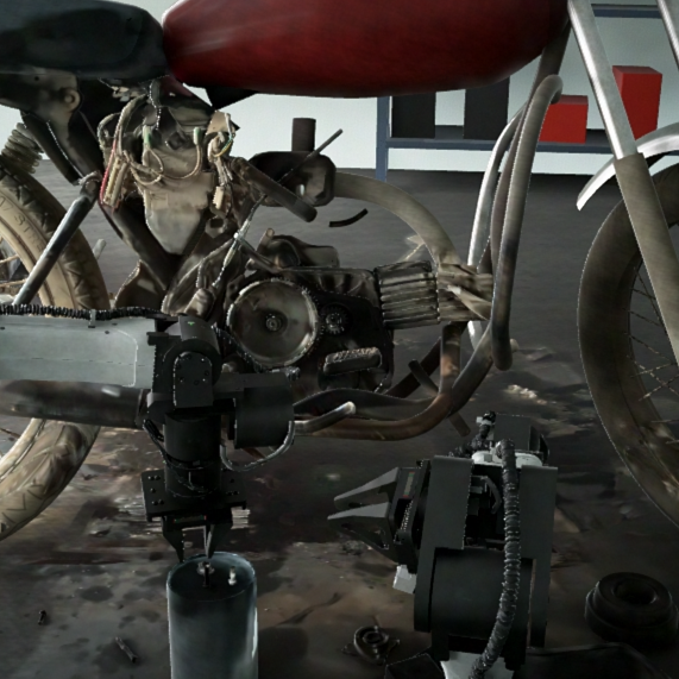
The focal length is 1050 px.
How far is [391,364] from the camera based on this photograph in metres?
1.355

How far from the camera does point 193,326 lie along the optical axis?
3.357 feet

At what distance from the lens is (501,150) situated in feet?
5.141

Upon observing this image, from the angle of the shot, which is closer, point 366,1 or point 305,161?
point 366,1

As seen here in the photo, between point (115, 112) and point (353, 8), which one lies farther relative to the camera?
point (115, 112)

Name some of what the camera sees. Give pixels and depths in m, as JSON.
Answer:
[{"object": "metal canister", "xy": [212, 637], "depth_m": 1.129}, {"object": "motorcycle", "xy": [447, 12], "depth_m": 1.234}]

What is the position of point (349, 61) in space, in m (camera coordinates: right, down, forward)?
(0.012, -0.340, 1.278)

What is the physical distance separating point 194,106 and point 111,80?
10.5cm

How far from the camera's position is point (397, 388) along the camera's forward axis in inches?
57.89

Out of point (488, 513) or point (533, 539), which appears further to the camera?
point (488, 513)

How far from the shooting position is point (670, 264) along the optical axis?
126.8cm

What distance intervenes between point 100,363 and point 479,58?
0.610 metres

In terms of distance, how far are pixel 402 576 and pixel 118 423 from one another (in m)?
0.391

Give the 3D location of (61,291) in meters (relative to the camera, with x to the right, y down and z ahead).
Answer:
(-0.360, -0.062, 1.380)

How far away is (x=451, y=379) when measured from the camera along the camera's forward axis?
132.5cm

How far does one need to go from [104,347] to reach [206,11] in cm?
52.6

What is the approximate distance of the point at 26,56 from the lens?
50.16 inches

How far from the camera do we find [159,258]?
53.10 inches
